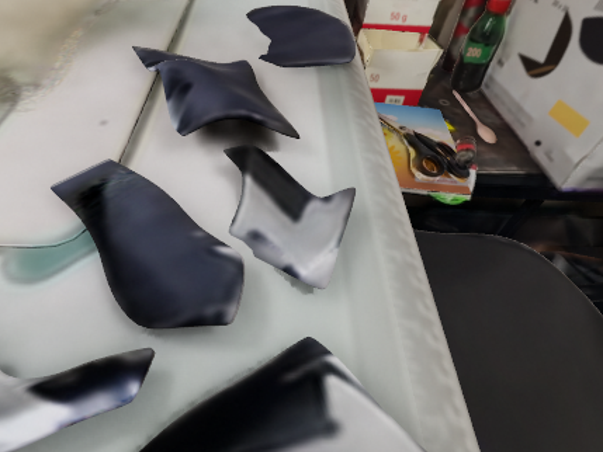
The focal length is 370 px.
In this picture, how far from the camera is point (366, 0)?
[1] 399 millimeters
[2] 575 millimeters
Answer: 2
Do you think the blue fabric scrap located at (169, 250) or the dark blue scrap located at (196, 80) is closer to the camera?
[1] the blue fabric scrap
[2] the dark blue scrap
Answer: 1
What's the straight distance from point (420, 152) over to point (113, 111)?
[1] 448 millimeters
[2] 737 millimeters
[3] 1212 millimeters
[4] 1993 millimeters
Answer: 1
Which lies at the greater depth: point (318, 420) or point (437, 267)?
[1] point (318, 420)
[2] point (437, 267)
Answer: 2
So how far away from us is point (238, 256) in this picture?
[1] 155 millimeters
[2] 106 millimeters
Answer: 2
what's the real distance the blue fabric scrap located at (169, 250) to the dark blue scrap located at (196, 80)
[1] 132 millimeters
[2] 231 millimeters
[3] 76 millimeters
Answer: 3
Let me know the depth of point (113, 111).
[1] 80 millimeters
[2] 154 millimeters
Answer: 2
